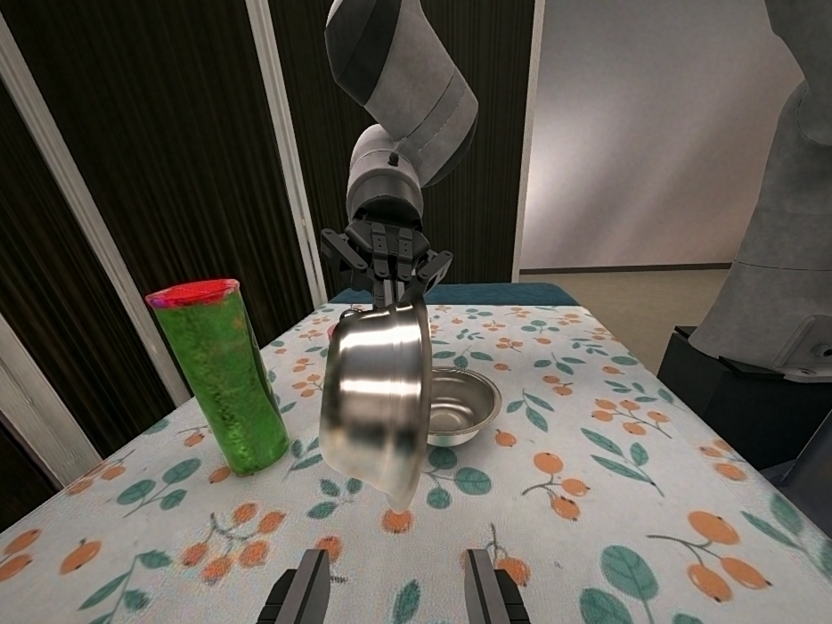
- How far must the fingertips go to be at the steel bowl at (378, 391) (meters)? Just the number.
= 0.067
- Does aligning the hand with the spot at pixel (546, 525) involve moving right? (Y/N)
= Y
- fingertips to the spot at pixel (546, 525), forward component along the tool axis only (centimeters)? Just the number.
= 12.6
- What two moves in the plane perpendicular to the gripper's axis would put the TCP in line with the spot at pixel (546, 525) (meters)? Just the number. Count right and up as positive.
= (0.119, -0.097)
